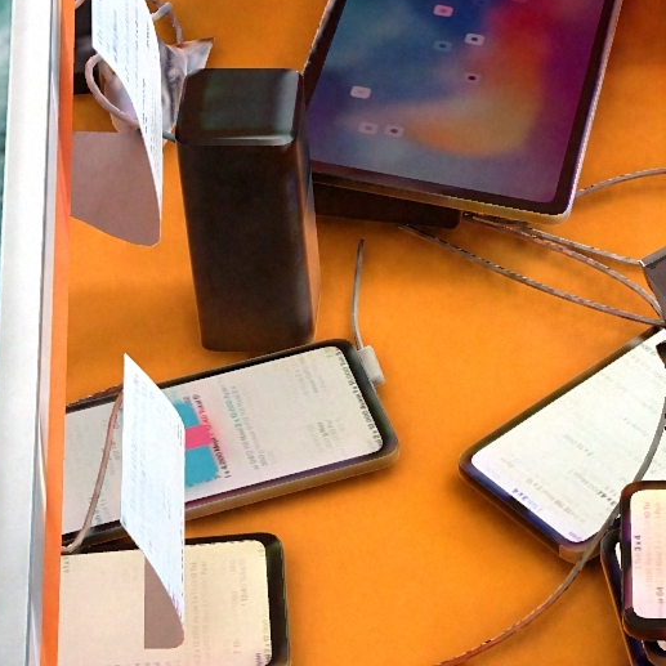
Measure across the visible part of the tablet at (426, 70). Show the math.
True size: about 14.3 cm
Edge pixels: (310, 50), (597, 100)
Size in the image = sqrt((597 - 310)^2 + (100 - 50)^2) = 291 px
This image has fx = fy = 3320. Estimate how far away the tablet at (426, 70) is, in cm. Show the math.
Depth = focal length * true size / size in the image = 3320 * 14.3 / 291 = 163.1 cm
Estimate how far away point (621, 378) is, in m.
1.503
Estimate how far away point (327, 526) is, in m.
1.466
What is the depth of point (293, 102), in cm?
148.1
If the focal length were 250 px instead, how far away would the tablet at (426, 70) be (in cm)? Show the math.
Depth = focal length * true size / size in the image = 250 * 14.3 / 291 = 12.3 cm
